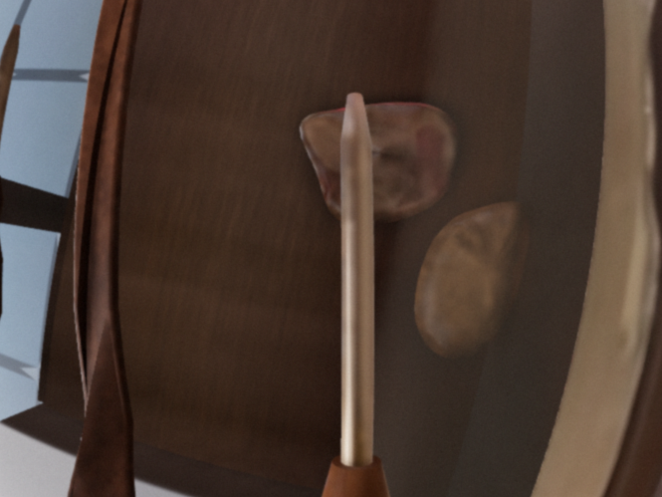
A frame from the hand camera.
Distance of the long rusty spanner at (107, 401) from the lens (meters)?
0.118
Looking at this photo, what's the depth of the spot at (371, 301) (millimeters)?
82
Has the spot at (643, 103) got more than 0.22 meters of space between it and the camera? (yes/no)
No.
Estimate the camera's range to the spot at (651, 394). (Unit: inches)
4.9
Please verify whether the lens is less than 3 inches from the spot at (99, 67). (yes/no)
No.
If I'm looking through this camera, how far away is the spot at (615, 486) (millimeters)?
123
